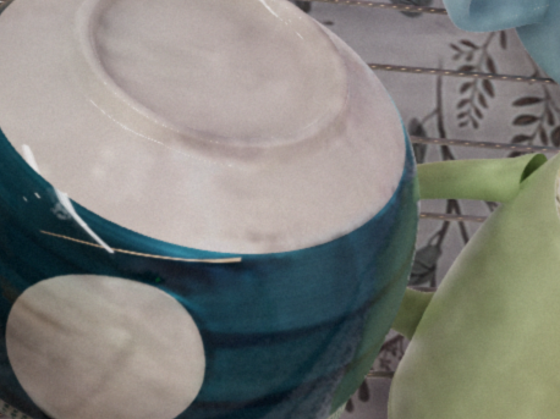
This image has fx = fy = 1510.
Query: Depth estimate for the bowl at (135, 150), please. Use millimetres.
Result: approx. 289 millimeters
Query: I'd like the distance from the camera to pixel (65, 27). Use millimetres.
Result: approx. 308 millimeters
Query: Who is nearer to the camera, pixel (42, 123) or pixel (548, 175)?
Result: pixel (42, 123)
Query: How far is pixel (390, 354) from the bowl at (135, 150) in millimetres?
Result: approx. 204 millimeters
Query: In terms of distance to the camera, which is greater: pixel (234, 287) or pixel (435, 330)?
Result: pixel (435, 330)
